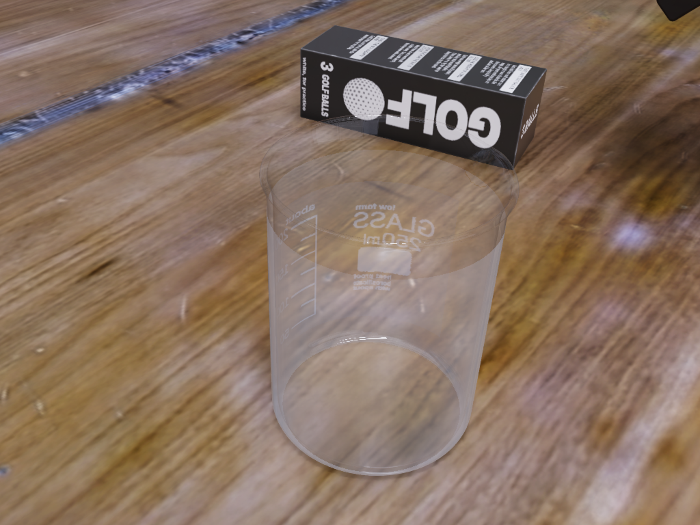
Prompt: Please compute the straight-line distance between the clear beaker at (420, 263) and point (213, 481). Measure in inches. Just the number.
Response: 4.1

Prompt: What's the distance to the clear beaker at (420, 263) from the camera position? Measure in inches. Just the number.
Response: 8.0

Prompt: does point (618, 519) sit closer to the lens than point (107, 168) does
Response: yes

